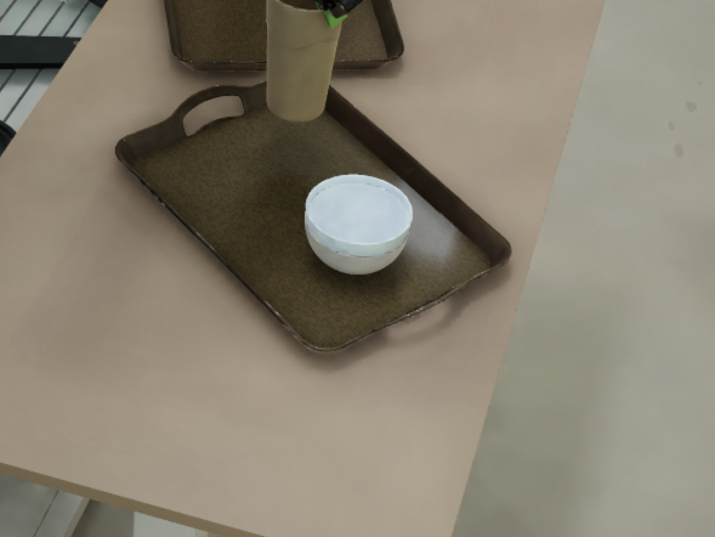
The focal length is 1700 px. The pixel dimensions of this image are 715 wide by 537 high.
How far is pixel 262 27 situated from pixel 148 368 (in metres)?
0.592

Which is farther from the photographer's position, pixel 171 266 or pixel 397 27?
pixel 397 27

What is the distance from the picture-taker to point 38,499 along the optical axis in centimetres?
254.8

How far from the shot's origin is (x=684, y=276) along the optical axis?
3.237 metres

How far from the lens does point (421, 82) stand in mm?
2102

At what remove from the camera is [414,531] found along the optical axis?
160.3cm

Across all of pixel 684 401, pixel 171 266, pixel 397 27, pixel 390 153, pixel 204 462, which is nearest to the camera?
pixel 204 462

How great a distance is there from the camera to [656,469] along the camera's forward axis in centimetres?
287.9

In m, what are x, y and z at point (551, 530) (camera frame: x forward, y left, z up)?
(2.761, -0.317, -0.428)

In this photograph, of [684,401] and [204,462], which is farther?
[684,401]

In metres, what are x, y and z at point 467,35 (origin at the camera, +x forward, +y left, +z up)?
(2.183, -0.142, 0.300)

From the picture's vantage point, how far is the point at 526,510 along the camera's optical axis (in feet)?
9.135

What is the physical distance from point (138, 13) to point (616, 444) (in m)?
1.226

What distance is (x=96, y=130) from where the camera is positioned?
6.449 ft

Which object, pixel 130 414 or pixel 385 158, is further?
pixel 385 158

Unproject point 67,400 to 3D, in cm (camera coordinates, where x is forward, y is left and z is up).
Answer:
(167.3, 28.2, -12.8)

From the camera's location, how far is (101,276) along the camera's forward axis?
5.902 feet

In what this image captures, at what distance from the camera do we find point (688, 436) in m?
2.941

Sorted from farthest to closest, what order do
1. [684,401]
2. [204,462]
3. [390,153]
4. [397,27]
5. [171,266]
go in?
[684,401], [397,27], [390,153], [171,266], [204,462]

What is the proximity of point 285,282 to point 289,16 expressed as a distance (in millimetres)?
282

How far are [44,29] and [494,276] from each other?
82.0cm

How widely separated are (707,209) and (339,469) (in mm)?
1910

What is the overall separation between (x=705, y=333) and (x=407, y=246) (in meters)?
1.391
